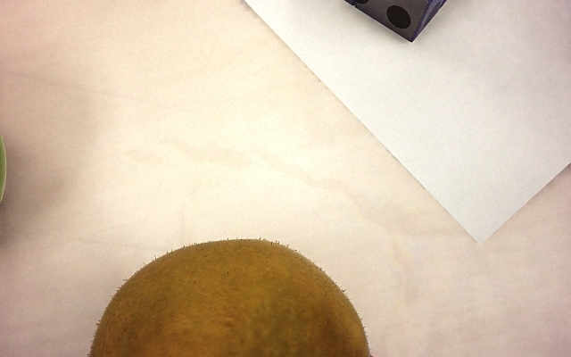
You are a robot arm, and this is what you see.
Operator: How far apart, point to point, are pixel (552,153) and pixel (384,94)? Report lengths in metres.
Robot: 0.065 m
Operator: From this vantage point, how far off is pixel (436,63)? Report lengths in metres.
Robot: 0.177 m
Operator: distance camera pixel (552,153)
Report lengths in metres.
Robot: 0.164 m
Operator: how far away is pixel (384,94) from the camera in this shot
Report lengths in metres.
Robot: 0.173 m
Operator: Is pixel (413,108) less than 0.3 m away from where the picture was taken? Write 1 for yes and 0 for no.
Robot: 1
